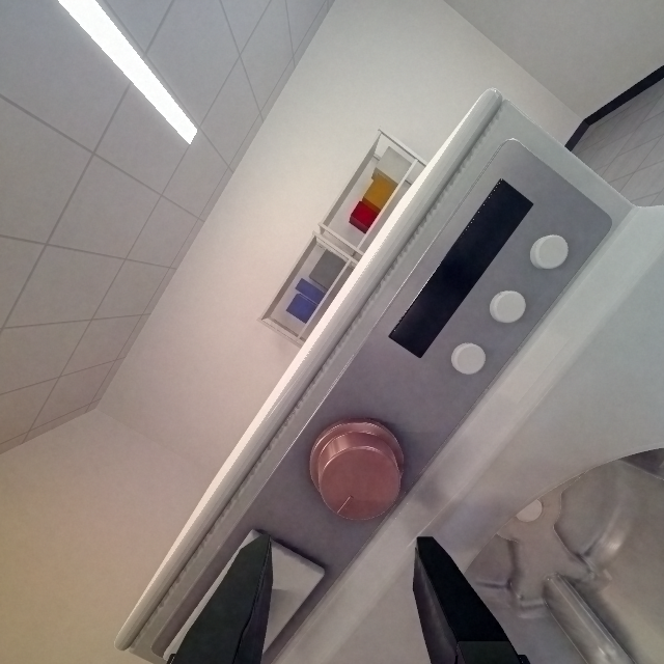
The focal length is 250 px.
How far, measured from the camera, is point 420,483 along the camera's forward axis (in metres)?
0.144

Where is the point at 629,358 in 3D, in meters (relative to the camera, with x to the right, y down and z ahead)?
(0.137, 0.012, 0.118)

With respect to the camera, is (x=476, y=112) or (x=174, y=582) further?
(x=174, y=582)

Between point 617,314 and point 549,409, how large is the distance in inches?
2.03

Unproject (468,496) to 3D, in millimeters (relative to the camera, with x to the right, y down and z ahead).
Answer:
(68, 82, 126)

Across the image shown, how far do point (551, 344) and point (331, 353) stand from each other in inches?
4.29

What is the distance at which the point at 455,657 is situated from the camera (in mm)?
66

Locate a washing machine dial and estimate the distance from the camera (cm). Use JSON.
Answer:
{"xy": [375, 459], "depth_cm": 11.8}

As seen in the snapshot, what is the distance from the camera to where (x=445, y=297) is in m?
0.126

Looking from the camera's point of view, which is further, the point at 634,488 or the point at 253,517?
the point at 634,488

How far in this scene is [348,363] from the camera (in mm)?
131

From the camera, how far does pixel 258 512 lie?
0.142 m

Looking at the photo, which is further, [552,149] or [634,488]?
[634,488]

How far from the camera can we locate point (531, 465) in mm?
125

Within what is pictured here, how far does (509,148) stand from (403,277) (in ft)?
0.244

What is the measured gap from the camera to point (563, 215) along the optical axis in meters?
0.122

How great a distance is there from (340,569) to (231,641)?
10.4 centimetres

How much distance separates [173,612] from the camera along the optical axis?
0.151 metres
